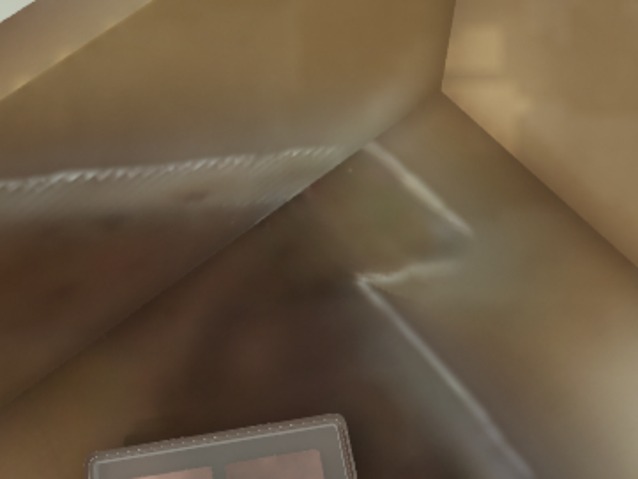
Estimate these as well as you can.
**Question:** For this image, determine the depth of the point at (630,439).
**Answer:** The point at (630,439) sits about 0.159 m away.

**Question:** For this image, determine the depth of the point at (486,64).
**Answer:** The point at (486,64) sits about 0.172 m away.

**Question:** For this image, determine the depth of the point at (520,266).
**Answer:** The point at (520,266) sits about 0.175 m away.

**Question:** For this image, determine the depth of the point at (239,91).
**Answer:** The point at (239,91) sits about 0.136 m away.

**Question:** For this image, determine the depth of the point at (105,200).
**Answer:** The point at (105,200) sits about 0.131 m away.

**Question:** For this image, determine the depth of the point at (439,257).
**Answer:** The point at (439,257) sits about 0.176 m away.

